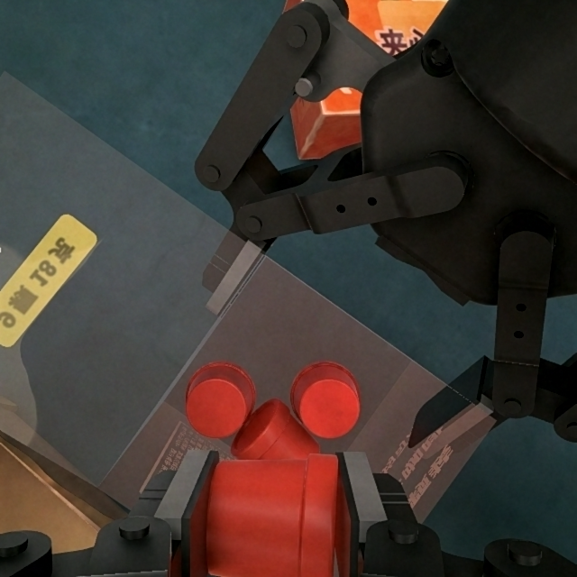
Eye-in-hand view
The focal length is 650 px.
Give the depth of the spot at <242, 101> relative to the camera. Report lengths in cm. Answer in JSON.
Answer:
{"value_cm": 17.0}
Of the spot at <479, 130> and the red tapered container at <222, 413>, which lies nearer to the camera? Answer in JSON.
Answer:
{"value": "spot at <479, 130>"}
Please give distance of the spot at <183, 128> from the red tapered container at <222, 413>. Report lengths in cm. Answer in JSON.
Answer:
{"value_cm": 18.0}
